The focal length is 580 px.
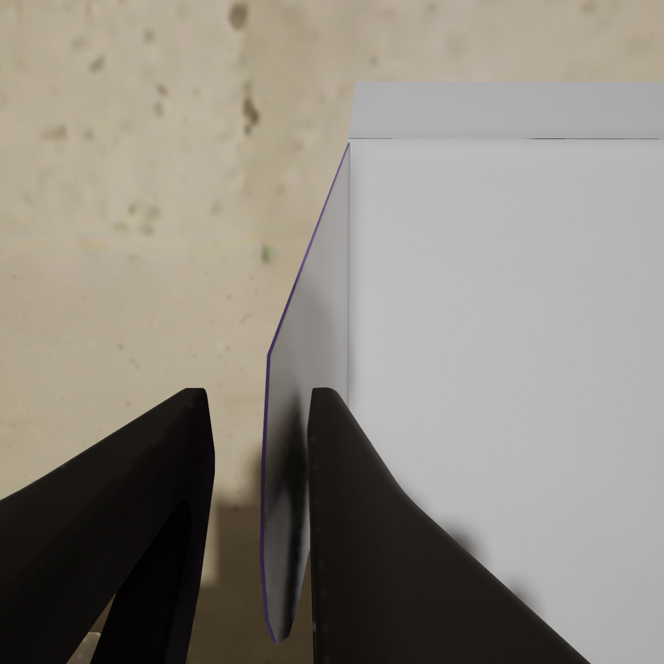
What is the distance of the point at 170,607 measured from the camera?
65 millimetres

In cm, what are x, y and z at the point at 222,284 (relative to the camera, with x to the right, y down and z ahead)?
(-6.1, -2.7, 32.7)

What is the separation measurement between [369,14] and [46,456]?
12.14 inches

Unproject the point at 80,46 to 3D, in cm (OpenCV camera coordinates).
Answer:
(-14.0, -15.9, 32.5)

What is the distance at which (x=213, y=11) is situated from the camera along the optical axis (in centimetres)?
31.7

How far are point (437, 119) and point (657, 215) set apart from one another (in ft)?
0.209

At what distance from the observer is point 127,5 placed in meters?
0.321

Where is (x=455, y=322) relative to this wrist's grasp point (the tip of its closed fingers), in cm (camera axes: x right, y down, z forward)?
(4.0, -1.5, 6.2)

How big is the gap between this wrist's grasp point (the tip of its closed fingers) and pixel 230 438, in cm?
26.0

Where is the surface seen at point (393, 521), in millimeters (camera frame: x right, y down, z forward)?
(4, 13, 41)

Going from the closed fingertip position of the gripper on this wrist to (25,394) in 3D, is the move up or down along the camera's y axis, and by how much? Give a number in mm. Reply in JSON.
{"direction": "down", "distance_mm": 24}

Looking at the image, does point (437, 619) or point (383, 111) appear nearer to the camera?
point (437, 619)

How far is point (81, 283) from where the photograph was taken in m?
0.335

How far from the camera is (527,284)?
148mm

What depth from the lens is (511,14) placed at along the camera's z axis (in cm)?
30.2

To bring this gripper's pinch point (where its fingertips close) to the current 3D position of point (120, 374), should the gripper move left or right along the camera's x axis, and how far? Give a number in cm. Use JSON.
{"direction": "left", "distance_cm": 11.3}

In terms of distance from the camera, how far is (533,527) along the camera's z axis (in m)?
0.128

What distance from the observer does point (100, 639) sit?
0.205ft

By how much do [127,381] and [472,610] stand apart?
330 millimetres

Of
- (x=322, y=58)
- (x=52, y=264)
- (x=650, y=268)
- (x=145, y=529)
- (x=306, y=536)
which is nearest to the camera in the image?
(x=145, y=529)

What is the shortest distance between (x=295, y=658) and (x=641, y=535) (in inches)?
10.67

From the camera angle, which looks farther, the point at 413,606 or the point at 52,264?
the point at 52,264

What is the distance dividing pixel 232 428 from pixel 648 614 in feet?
0.800

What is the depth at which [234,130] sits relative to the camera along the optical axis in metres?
0.320

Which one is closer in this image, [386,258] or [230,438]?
[386,258]

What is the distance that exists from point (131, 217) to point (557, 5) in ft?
0.830

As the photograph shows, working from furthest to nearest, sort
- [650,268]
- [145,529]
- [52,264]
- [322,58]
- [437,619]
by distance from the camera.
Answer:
[52,264]
[322,58]
[650,268]
[145,529]
[437,619]
